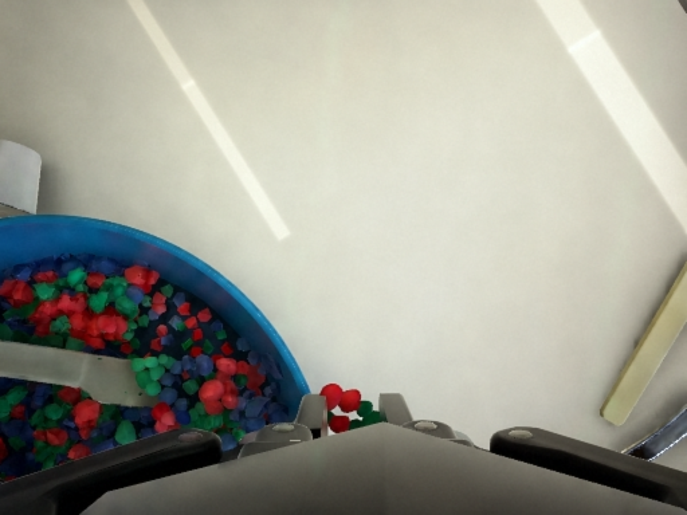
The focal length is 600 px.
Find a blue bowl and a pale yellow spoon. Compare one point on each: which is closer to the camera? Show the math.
Blue bowl: pixel (164, 256), depth ≈ 19.1 cm
Pale yellow spoon: pixel (619, 409), depth ≈ 24.3 cm
Compare the depths: 19.1 < 24.3
Closer to the camera: blue bowl
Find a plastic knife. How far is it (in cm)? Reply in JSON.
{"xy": [103, 381], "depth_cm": 20.5}
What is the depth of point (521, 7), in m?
0.249
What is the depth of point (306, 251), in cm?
24.8
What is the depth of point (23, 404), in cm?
21.4
